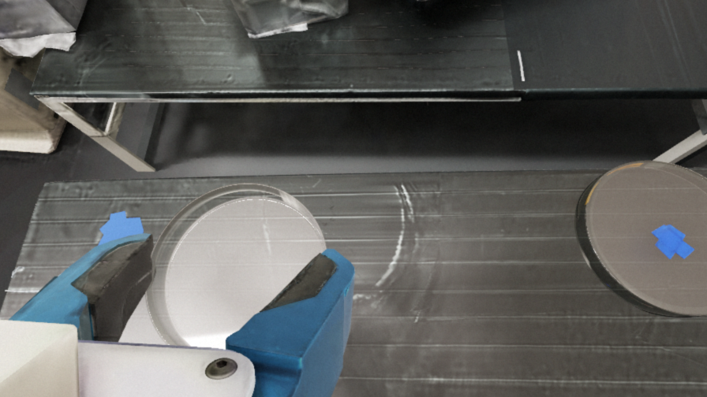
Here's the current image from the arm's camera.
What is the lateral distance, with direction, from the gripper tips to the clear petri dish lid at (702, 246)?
Right: 25.4 cm.
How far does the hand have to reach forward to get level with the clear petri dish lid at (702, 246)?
4.5 cm.
